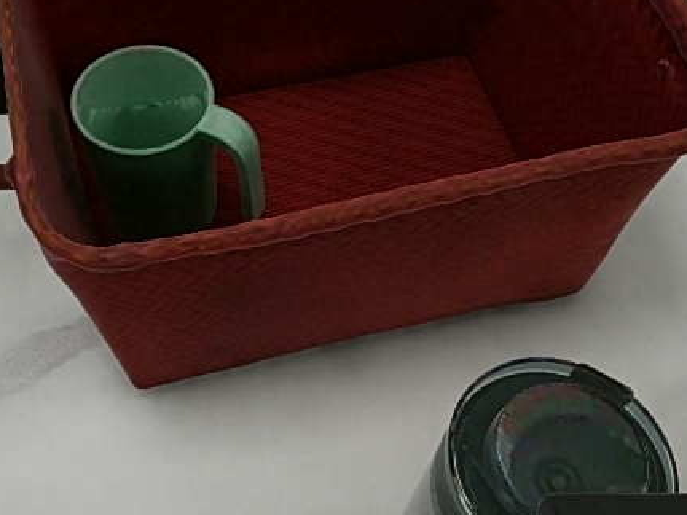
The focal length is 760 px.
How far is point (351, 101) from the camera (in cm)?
60.5
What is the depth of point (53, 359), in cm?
50.5
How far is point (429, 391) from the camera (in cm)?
49.2
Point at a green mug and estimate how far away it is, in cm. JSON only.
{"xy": [141, 136], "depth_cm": 53.8}
